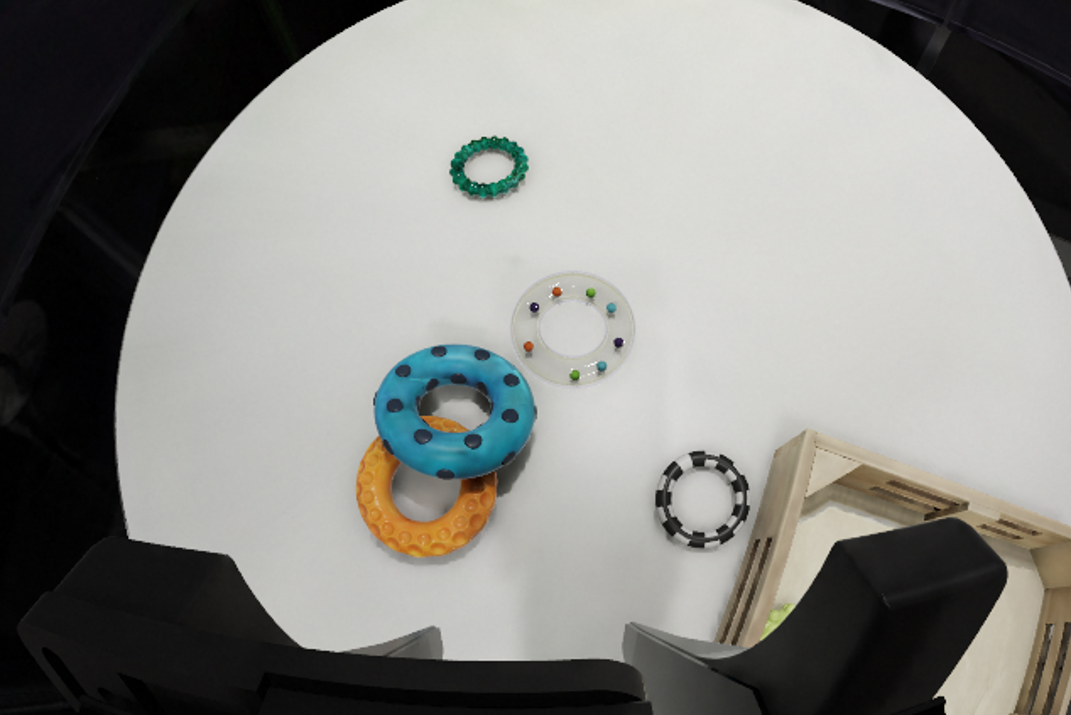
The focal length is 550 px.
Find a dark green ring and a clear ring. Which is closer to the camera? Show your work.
Dark green ring: pixel (497, 186), depth ≈ 41.4 cm
Clear ring: pixel (570, 289), depth ≈ 36.0 cm
Depths: 36.0 < 41.4
Closer: clear ring
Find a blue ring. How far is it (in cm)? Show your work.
Pixel: (512, 428)
Opposite edges: (380, 436), (528, 386)
Size in the image = √((528 - 380)² + (436 - 386)²) = 156 px
True size ≈ 9.2 cm
Distance = focal length × true size / size in the image = 550 × 9.2 / 156 = 32.4 cm
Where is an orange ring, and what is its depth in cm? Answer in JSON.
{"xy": [379, 506], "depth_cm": 31.2}
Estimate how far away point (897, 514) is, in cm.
28.6
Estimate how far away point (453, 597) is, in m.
0.31
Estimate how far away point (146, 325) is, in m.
0.42
